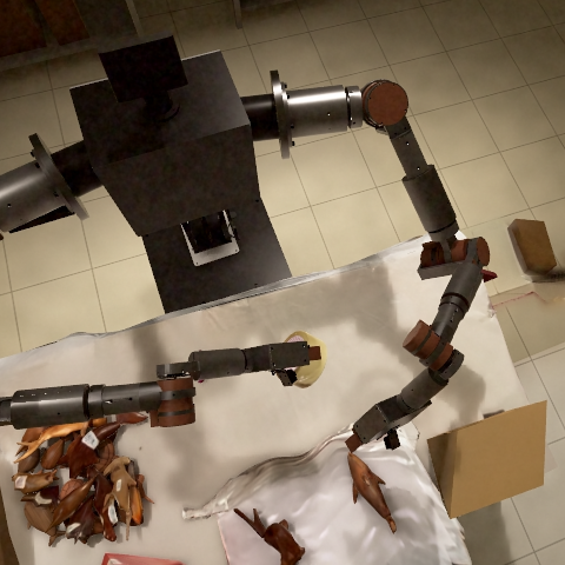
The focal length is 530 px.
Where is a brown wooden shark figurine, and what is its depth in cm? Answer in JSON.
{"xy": [369, 493], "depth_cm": 120.1}
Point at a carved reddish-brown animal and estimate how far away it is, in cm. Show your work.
Location: (99, 496)
Edges: (97, 469), (115, 540)
Span in the image = √((115 − 97)² + (540 − 469)²) = 73 px
Physical span ≈ 16.3 cm
Depth = focal length × physical span / span in the image = 530 × 16.3 / 73 = 118.3 cm
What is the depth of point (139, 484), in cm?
124.9
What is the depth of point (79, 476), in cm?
124.1
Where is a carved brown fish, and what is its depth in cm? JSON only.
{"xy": [71, 504], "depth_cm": 119.3}
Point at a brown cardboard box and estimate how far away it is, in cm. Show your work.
Location: (477, 447)
Edges: (436, 480), (544, 441)
Span in the image = √((544 − 436)² + (480 − 441)²) = 115 px
Physical span ≈ 24.0 cm
Depth = focal length × physical span / span in the image = 530 × 24.0 / 115 = 110.6 cm
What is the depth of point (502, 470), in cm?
103.6
